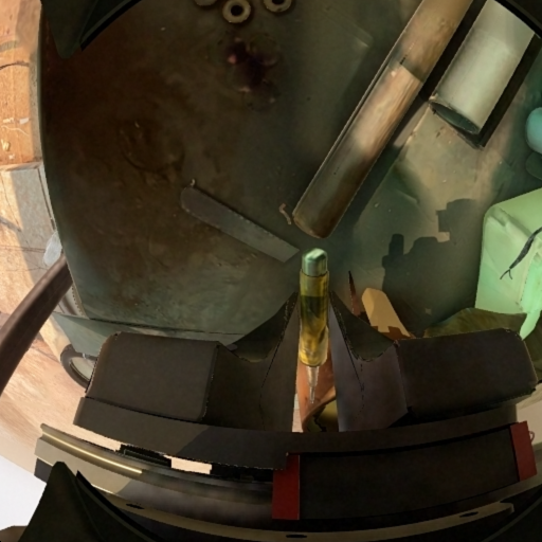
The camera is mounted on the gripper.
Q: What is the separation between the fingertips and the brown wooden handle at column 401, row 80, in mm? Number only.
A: 148
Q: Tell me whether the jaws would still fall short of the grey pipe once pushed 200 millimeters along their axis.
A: No.
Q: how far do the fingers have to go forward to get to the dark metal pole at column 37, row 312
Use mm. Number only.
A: 22
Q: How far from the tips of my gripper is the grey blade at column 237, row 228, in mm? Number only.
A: 135
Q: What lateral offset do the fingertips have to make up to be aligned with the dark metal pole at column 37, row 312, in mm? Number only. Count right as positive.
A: -318
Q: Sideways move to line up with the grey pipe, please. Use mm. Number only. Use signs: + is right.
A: 133
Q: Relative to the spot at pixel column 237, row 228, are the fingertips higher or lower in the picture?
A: Lower.
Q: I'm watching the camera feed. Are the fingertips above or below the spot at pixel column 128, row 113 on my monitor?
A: Below.
